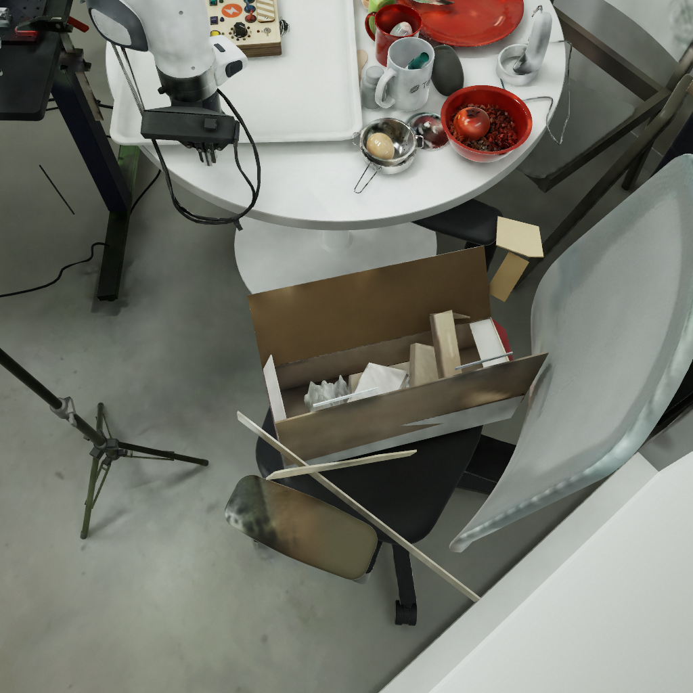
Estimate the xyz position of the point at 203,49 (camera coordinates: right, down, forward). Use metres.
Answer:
(-0.199, -0.414, 0.941)

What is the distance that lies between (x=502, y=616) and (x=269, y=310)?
910mm

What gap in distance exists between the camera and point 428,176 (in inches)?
47.44

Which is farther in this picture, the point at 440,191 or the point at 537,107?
the point at 537,107

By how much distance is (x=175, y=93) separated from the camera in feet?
3.249

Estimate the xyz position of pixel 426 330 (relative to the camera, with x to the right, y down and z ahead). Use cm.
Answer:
(14.4, -2.9, 122.6)

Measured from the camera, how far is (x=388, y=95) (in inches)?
49.55

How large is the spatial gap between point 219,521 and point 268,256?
2.506 feet

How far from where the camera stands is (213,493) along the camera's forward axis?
168.5cm

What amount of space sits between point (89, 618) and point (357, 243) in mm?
1201

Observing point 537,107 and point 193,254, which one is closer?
point 537,107

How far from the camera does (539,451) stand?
915 millimetres

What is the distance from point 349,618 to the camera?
1.565 metres

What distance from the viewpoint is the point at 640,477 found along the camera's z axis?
167.4cm

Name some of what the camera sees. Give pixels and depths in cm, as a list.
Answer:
- white printed mug [413,92]: 122.8 cm
- red bowl [511,105]: 122.6 cm
- steel colander [406,135]: 121.5 cm
- open cardboard carton [359,312]: 118.8 cm

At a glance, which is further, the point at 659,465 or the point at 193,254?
the point at 193,254

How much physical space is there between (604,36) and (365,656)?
182.9cm

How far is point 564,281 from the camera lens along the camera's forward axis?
108.5 cm
